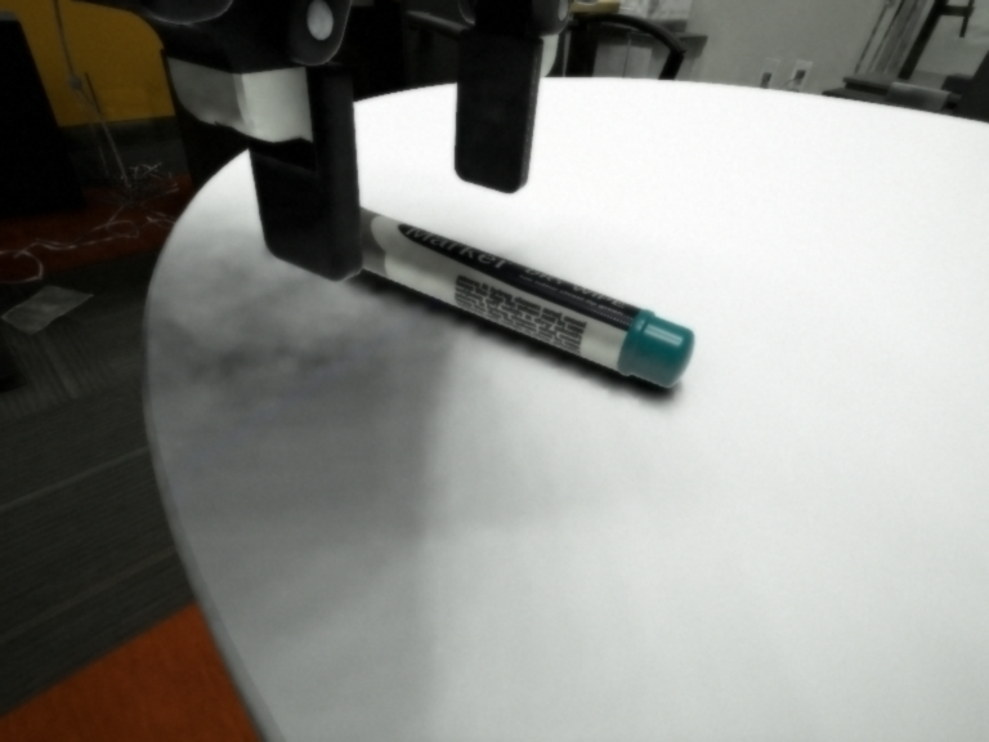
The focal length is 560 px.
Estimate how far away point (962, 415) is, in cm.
13.2
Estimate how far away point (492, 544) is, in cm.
9.4
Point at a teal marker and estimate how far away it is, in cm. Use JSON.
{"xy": [464, 277], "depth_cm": 14.0}
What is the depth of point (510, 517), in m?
0.10
